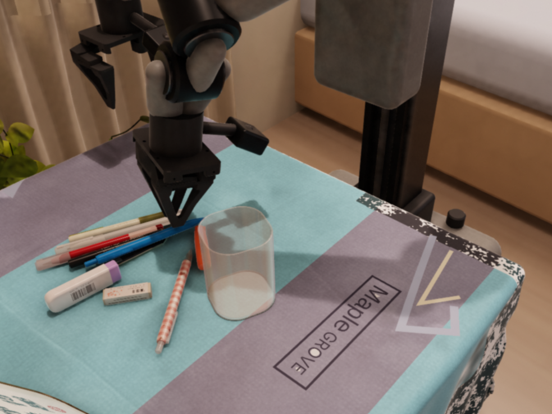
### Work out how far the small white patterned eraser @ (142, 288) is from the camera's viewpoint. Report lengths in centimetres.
~63.0 cm

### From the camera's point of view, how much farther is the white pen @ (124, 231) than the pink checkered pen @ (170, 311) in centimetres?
~10.5 cm

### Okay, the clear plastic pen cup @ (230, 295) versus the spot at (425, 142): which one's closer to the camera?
The clear plastic pen cup @ (230, 295)

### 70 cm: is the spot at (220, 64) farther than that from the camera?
No

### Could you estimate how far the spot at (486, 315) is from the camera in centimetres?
~60.1 cm

